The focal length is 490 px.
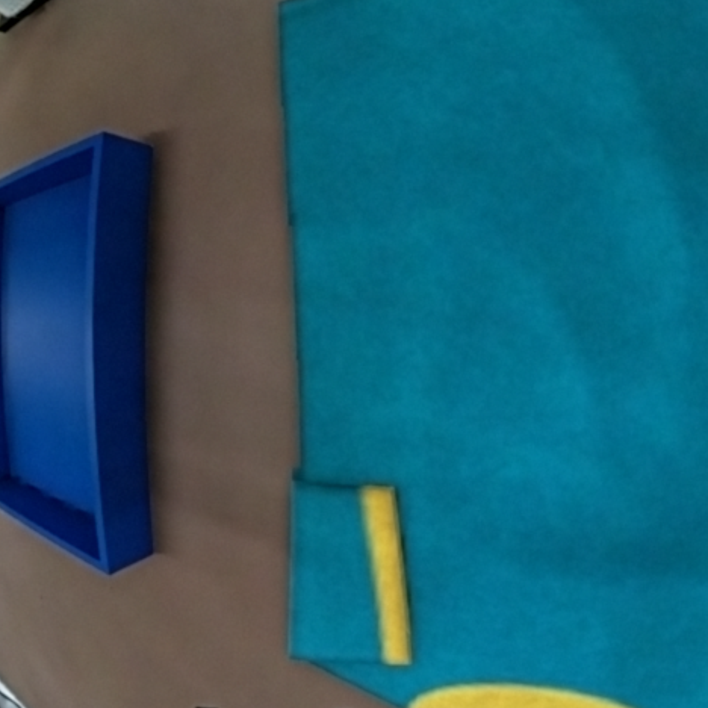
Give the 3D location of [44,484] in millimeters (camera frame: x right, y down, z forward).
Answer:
(-271, 113, 362)

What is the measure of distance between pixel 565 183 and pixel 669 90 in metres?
0.071

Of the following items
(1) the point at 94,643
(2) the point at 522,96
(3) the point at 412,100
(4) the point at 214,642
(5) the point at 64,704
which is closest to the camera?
(2) the point at 522,96

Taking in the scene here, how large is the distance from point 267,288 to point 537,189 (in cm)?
14.5

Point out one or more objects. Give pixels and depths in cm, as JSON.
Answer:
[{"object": "box", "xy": [53, 248], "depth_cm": 33.4}]

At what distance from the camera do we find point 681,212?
170 millimetres

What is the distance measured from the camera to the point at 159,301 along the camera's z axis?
0.959ft

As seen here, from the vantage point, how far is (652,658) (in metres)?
0.177

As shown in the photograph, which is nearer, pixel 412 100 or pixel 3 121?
pixel 412 100

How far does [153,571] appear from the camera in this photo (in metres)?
0.314

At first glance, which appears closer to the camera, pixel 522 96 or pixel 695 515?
pixel 695 515

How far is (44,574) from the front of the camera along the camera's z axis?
39.0cm

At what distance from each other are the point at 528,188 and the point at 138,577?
0.362 meters

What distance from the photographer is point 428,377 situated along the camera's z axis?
0.221m

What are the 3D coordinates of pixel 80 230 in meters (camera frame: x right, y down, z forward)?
(-0.199, -0.095, 0.318)

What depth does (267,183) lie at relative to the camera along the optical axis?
255 mm

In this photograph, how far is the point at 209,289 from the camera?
0.902ft

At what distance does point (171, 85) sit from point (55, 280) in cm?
17.6
